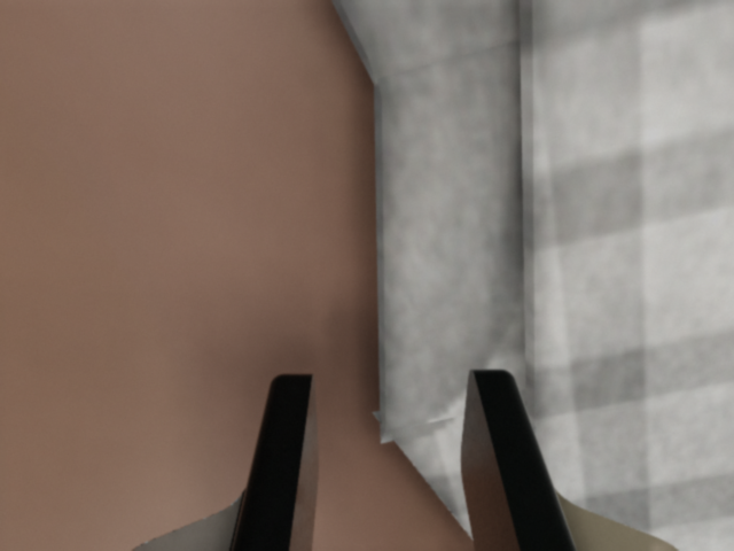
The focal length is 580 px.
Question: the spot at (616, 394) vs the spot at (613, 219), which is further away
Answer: The spot at (616, 394).

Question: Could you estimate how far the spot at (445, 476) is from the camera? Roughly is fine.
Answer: Around 13 cm.

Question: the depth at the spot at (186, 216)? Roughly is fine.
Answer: Around 11 cm.

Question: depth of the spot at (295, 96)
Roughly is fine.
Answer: Around 10 cm.

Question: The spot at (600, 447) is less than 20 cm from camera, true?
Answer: Yes.

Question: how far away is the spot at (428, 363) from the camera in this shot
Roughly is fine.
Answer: Around 12 cm.

